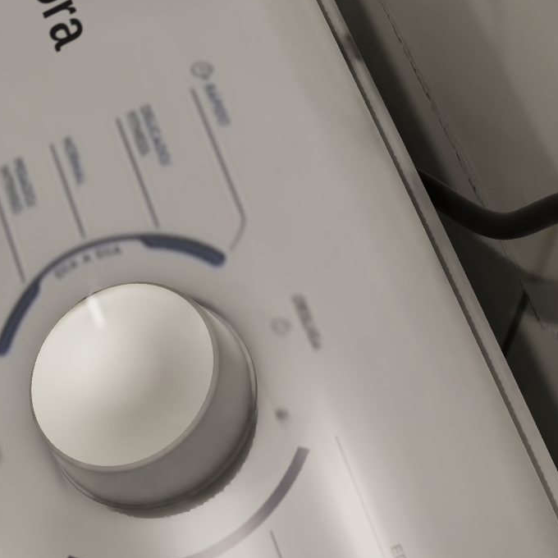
the washer dial at (136, 420) est. width: 2.3 in
the washer dial at (136, 420) depth: 17.0 in
